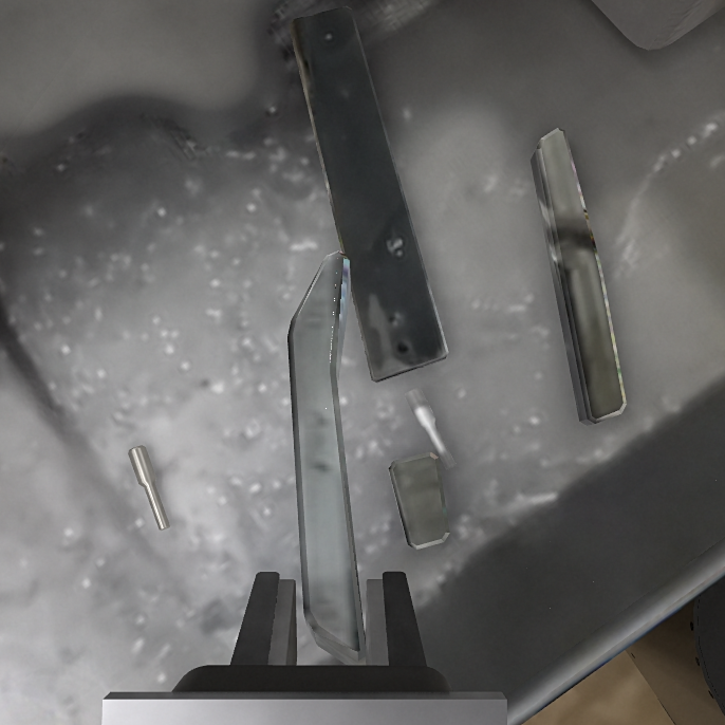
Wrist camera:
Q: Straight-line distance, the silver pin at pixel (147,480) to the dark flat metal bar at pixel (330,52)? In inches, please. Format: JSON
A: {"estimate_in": 6.3}
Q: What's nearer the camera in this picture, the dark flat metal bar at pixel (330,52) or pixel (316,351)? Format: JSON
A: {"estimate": "pixel (316,351)"}
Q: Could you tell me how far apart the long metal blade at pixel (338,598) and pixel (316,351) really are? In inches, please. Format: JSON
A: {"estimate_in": 2.1}
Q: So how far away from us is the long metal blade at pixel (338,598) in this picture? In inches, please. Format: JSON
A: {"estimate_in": 6.7}
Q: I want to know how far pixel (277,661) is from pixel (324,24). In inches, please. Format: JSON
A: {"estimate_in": 9.3}
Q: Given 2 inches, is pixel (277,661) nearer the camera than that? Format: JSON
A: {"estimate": false}
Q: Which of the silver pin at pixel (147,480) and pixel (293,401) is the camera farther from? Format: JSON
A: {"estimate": "silver pin at pixel (147,480)"}
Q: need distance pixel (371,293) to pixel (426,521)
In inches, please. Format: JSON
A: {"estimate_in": 3.1}
